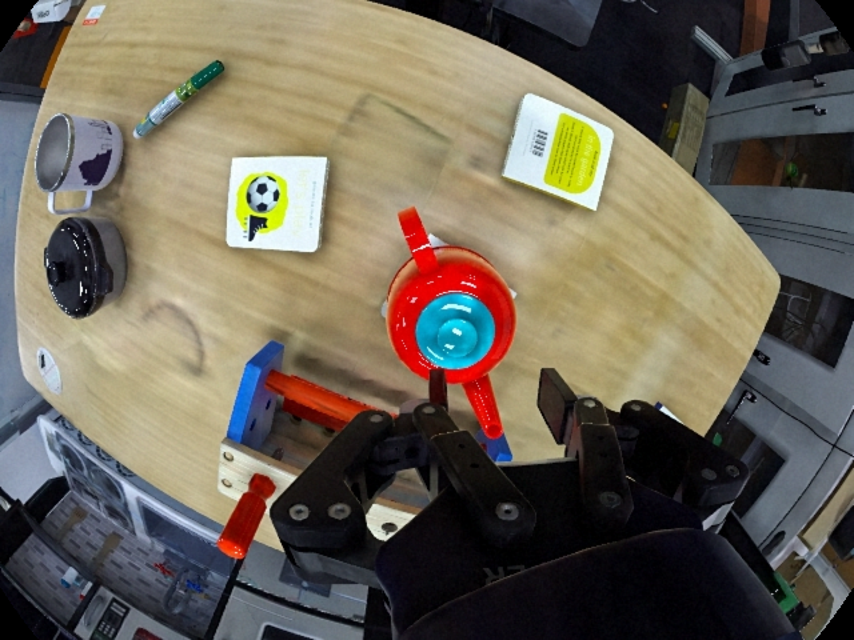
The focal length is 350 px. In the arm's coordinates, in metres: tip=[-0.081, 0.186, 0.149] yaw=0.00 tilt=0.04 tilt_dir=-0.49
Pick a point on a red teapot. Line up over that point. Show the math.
Red teapot: pixel (427, 262)
Spot straight below the gripper: (473, 338)
Error right in the image ≈ -0.030 m
Error up in the image ≈ 0.050 m
Image right, in the arm's axes = (cos(yaw), sin(yaw)) = (cos(0.00), sin(0.00)) = (1.000, 0.000)
Image up, in the arm's axes = (-sin(yaw), cos(yaw)) = (0.000, 1.000)
Move = error right × image right + error up × image up = -0.030 × (1.000, 0.000) + 0.050 × (0.000, 1.000) = (-0.030, 0.050) m
New position = tip + move = (-0.081, 0.186) + (-0.030, 0.050) = (-0.111, 0.236) m
Length of the move = √((-0.030)² + 0.050²) = 0.058 m
Lined up to begin with (within 0.02 m)? 0.058 ≥ 0.02, so no
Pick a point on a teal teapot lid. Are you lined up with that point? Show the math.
Teal teapot lid: pixel (455, 320)
Spot straight below the gripper: (473, 338)
Error right in the image ≈ -0.012 m
Error up in the image ≈ 0.012 m
Image right, in the arm's axes = (cos(yaw), sin(yaw)) = (cos(0.00), sin(0.00)) = (1.000, 0.000)
Image up, in the arm's axes = (-sin(yaw), cos(yaw)) = (0.000, 1.000)
Move = error right × image right + error up × image up = -0.012 × (1.000, 0.000) + 0.012 × (0.000, 1.000) = (-0.012, 0.012) m
New position = tip + move = (-0.081, 0.186) + (-0.012, 0.012) = (-0.093, 0.198) m
Length of the move = √((-0.012)² + 0.012²) = 0.017 m
Lined up (within 0.02 m)? 0.017 < 0.02, so yes
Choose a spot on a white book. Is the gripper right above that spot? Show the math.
White book: pixel (264, 203)
Spot straight below the gripper: (473, 338)
Error right in the image ≈ -0.183 m
Error up in the image ≈ 0.101 m
Image right, in the arm's axes = (cos(yaw), sin(yaw)) = (cos(0.00), sin(0.00)) = (1.000, 0.000)
Image up, in the arm's axes = (-sin(yaw), cos(yaw)) = (0.000, 1.000)
Move = error right × image right + error up × image up = -0.183 × (1.000, 0.000) + 0.101 × (0.000, 1.000) = (-0.183, 0.101) m
New position = tip + move = (-0.081, 0.186) + (-0.183, 0.101) = (-0.264, 0.287) m
Length of the move = √((-0.183)² + 0.101²) = 0.209 m
Lined up (within 0.02 m)? 0.209 ≥ 0.02, so no
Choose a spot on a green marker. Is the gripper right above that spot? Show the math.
Green marker: pixel (187, 90)
Spot straight below the gripper: (473, 338)
Error right in the image ≈ -0.280 m
Error up in the image ≈ 0.241 m
Image right, in the arm's axes = (cos(yaw), sin(yaw)) = (cos(0.00), sin(0.00)) = (1.000, 0.000)
Image up, in the arm's axes = (-sin(yaw), cos(yaw)) = (0.000, 1.000)
Move = error right × image right + error up × image up = -0.280 × (1.000, 0.000) + 0.241 × (0.000, 1.000) = (-0.280, 0.241) m
New position = tip + move = (-0.081, 0.186) + (-0.280, 0.241) = (-0.361, 0.427) m
Length of the move = √((-0.280)² + 0.241²) = 0.369 m
Lined up (within 0.02 m)? 0.369 ≥ 0.02, so no
